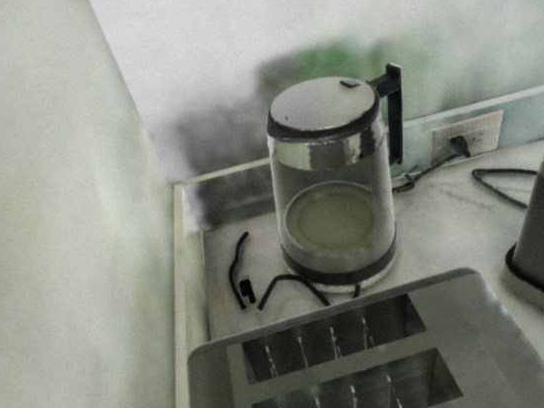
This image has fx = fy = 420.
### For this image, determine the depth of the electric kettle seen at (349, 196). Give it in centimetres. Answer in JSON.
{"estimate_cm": 48.0}

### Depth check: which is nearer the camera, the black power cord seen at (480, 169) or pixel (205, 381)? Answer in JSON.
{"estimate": "pixel (205, 381)"}

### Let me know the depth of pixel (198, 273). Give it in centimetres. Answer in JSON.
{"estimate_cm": 61.0}

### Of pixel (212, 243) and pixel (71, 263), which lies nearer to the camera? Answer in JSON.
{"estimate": "pixel (71, 263)"}

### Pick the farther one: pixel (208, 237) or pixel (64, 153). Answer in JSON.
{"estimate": "pixel (208, 237)"}

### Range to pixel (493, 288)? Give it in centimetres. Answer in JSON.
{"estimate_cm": 55.3}

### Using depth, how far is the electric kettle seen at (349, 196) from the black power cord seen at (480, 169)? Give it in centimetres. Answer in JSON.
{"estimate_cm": 33.7}

